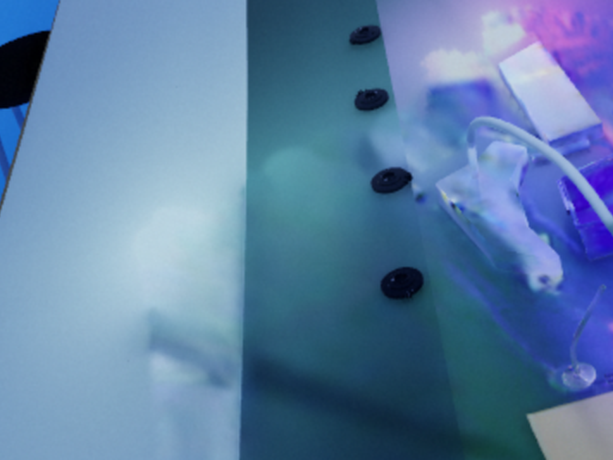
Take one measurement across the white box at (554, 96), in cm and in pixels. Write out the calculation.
Physical size: about 8.3 cm
Endpoints: (526, 115), (573, 85)
Size in pixels = sqrt((573 - 526)^2 + (115 - 85)^2) = 56 px
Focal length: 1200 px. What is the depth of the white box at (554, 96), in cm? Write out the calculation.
Depth = focal length * physical size / size in pixels = 1200 * 8.3 / 56 = 177.9 cm
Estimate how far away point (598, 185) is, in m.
1.50
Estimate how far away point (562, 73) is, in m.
1.73
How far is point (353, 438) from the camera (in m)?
1.31
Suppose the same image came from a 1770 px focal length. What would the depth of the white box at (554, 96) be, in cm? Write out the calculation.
Depth = focal length * physical size / size in pixels = 1770 * 8.3 / 56 = 262.3 cm
